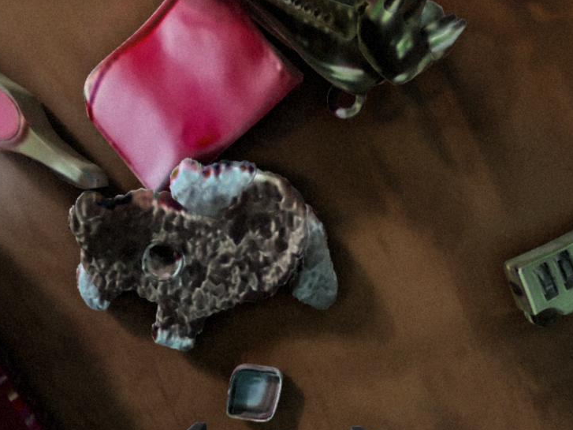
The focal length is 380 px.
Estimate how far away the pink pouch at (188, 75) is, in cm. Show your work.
Real size ≈ 5.1 cm
Endpoints: (108, 143), (253, 21)
Size in pixels = √((253 − 108)² + (143 − 21)²) = 189 px
Distance = focal length × real size ÷ size in pixels = 380 × 5.1 ÷ 189 = 10.3 cm
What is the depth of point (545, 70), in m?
0.10
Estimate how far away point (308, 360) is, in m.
0.13
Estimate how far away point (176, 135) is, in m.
0.10
